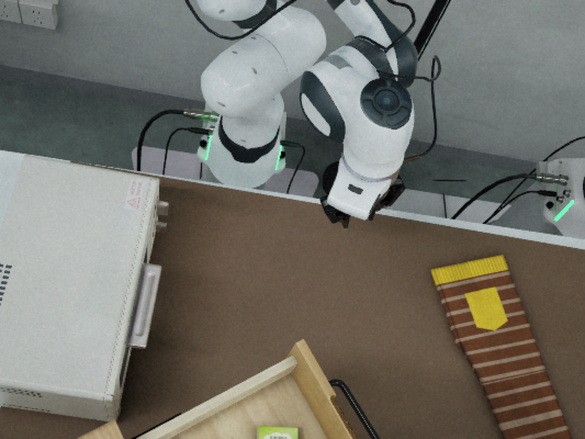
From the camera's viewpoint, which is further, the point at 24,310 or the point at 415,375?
the point at 415,375

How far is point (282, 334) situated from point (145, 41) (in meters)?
1.097

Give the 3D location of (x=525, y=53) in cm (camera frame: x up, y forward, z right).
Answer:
(43.7, 200.5, 61.1)

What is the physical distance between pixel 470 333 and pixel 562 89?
1.006 meters

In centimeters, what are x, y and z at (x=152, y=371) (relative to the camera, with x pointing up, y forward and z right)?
(-25.8, 129.0, -23.9)

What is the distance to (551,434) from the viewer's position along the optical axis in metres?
1.363

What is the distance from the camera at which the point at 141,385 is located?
1277mm

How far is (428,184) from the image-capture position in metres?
2.444

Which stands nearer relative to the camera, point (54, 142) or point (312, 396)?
point (312, 396)

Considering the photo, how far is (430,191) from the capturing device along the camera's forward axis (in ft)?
7.989

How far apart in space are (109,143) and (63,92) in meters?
0.226

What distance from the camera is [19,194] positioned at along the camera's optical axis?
3.855 ft

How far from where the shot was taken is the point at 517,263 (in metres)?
1.507

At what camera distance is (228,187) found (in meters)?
1.465

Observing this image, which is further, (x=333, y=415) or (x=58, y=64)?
(x=58, y=64)

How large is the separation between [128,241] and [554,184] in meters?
1.024

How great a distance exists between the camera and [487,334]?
1.422 metres
